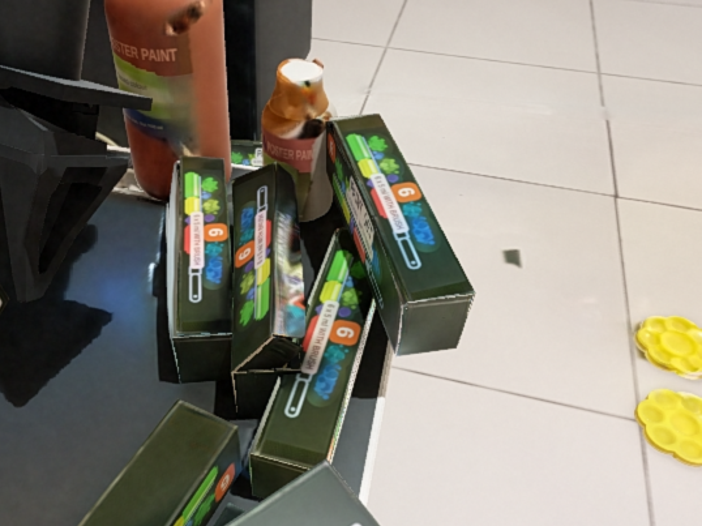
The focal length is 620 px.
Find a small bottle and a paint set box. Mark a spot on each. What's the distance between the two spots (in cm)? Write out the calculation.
Small bottle: at (290, 98), depth ≈ 41.0 cm
Paint set box: at (375, 209), depth ≈ 35.5 cm
Offset in the image plane ≈ 9.5 cm
Depth offset = 41.0 − 35.5 = 5.5 cm
Total distance = √(offset in the image plane² + depth offset²) = √(9.5² + 5.5²) = 11.0 cm
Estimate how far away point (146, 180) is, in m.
0.480
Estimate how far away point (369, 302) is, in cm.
35.7
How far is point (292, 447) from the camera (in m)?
0.292
